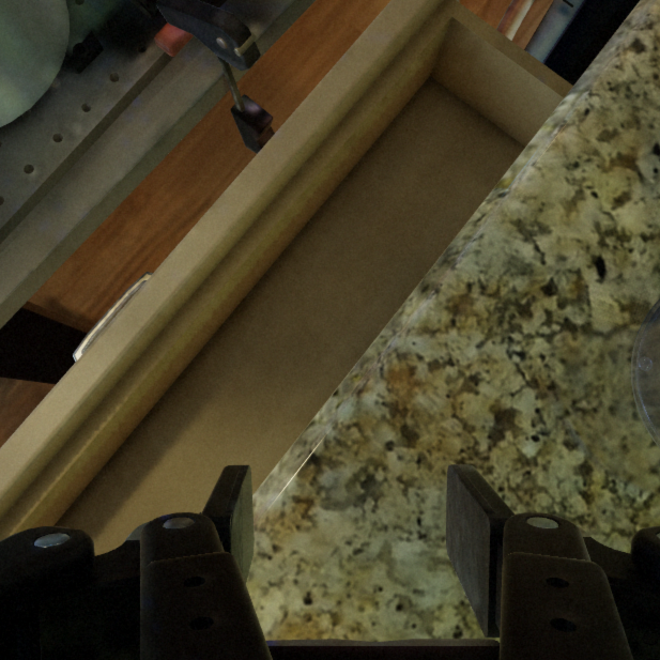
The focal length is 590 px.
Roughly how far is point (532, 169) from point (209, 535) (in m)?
0.282

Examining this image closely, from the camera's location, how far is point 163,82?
0.379 m

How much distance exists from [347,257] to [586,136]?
183mm

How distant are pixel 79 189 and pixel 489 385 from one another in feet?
0.890

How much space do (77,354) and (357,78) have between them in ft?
0.827

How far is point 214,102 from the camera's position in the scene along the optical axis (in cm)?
39.7

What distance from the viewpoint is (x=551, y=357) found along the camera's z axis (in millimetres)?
298

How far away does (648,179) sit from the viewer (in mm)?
316

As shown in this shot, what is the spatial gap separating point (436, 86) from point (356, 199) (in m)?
0.115

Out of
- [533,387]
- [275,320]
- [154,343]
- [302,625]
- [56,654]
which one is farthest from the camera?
[275,320]

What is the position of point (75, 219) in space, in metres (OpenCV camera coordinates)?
(-0.157, -0.068, 0.362)

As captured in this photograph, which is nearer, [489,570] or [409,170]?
[489,570]

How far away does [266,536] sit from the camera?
27.7cm

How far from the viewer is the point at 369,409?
289 millimetres

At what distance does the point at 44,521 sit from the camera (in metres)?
0.374

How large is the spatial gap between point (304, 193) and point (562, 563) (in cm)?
33.1

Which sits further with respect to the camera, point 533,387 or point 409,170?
point 409,170

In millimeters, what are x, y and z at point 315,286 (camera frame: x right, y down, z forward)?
(-11, -33, 438)

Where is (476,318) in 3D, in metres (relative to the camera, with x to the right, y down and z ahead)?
(0.074, -0.006, 0.299)

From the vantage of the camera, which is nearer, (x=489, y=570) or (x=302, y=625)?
(x=489, y=570)

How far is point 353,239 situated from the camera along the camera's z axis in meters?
0.445

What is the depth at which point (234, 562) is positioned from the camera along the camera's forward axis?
0.240 feet

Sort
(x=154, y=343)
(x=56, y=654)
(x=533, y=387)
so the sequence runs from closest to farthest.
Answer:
(x=56, y=654)
(x=533, y=387)
(x=154, y=343)
